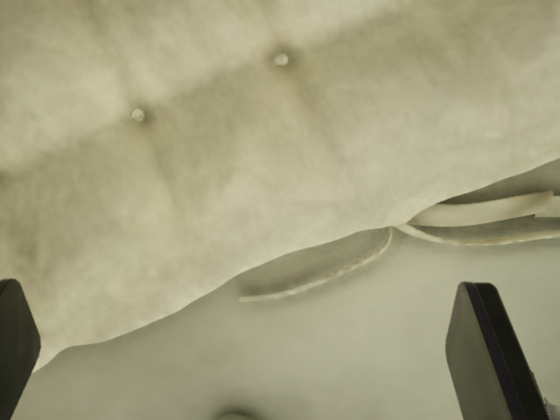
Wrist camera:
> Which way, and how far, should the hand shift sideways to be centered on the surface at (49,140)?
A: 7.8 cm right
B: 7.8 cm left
B
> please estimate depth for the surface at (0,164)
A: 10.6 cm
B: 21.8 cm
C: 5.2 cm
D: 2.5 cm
B
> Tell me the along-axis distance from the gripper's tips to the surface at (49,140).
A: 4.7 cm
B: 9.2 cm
B
